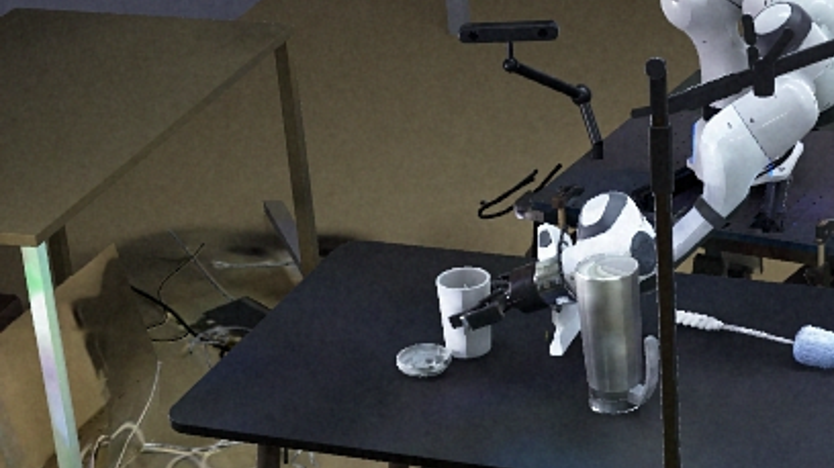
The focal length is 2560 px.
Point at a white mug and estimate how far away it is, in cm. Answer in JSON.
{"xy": [475, 283], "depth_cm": 409.5}
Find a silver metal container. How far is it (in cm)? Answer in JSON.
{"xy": [610, 389], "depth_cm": 386.3}
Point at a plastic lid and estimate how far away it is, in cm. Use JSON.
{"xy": [409, 362], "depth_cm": 408.0}
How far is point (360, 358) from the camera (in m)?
4.109
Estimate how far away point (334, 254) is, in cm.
447.3
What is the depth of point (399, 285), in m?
4.343
